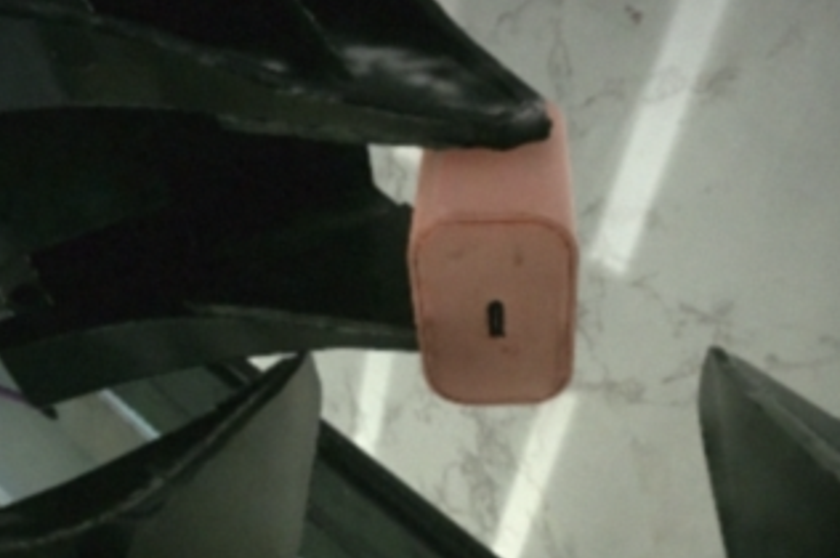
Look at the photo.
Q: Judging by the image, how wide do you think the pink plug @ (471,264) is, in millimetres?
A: 27 mm
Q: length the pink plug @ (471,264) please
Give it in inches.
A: 1.8 in
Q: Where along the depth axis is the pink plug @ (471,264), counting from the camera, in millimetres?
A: 133 mm
